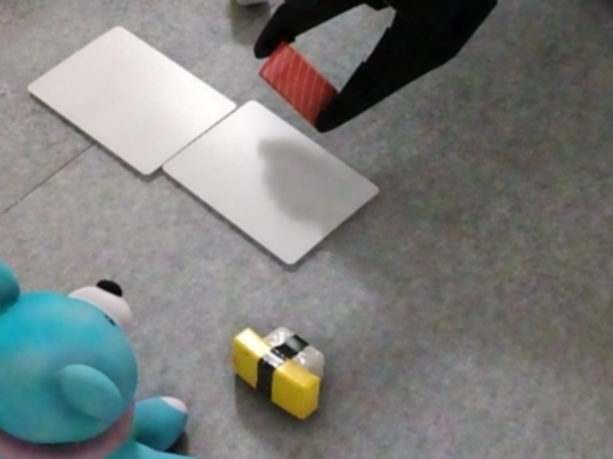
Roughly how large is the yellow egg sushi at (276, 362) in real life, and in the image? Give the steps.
Actual span: about 4.3 cm
Endpoints: (237, 334), (318, 392)
Span in the image = sqrt((318 - 237)^2 + (392 - 334)^2) = 100 px
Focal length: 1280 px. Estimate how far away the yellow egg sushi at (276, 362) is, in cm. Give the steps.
Depth = focal length * actual span / span in the image = 1280 * 4.3 / 100 = 55.0 cm
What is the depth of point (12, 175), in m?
0.61
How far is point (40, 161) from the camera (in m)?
0.61
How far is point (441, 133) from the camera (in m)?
0.64
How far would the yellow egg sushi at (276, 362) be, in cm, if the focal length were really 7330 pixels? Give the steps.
Depth = focal length * actual span / span in the image = 7330 * 4.3 / 100 = 315.2 cm
